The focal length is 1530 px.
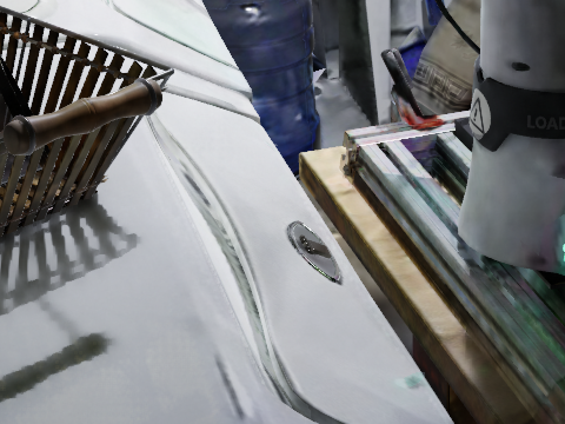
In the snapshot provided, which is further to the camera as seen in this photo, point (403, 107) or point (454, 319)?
point (403, 107)

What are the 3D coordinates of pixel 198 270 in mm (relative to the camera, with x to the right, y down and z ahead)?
(-55, 38, 1000)

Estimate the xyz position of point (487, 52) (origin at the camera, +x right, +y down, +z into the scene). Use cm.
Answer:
(15.2, -11.8, 113.6)

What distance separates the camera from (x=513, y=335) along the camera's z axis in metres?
1.110

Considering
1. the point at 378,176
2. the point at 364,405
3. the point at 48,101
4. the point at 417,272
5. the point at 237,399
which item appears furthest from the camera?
the point at 378,176

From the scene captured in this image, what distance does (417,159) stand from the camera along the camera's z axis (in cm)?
142.7

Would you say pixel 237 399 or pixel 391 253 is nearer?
pixel 237 399

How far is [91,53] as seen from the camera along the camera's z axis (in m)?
1.344

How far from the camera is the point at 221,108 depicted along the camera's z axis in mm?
1368

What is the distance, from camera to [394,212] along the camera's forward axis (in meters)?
1.342

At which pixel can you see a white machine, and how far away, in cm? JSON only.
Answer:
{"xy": [232, 151], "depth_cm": 126.5}

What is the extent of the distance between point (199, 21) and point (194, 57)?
0.448 feet

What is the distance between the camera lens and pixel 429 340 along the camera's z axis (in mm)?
1195

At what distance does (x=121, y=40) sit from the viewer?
1399 millimetres

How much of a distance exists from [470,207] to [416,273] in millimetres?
94

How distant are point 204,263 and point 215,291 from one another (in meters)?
0.038

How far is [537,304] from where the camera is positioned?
1.143 metres

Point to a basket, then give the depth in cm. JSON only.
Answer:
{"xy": [80, 154], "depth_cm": 103.6}

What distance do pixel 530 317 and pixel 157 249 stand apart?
0.294 metres
